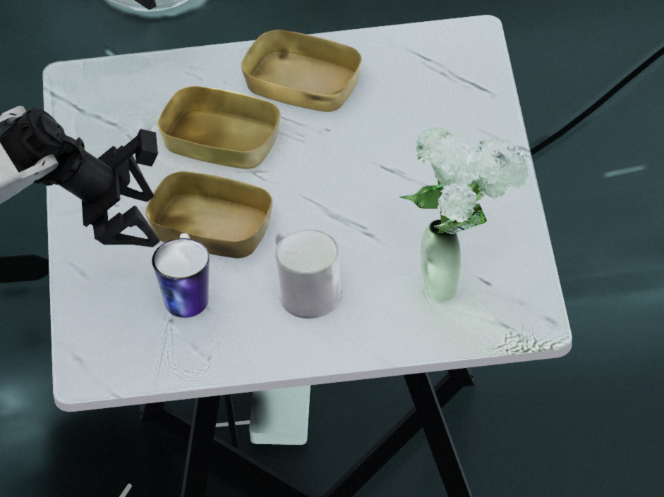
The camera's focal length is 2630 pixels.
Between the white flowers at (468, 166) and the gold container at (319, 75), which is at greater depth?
gold container
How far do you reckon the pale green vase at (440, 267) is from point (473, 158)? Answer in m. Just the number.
0.21
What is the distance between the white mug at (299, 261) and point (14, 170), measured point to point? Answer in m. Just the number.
0.47
